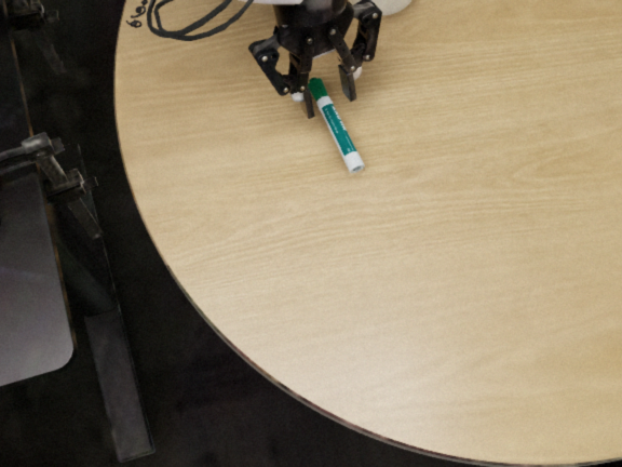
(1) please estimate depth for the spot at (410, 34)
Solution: 105.8cm
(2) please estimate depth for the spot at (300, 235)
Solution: 97.9cm
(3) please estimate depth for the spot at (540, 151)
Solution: 101.1cm
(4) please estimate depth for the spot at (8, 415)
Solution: 163.5cm
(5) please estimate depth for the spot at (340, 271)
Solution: 96.6cm
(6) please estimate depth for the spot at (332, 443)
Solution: 162.2cm
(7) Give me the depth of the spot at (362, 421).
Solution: 91.6cm
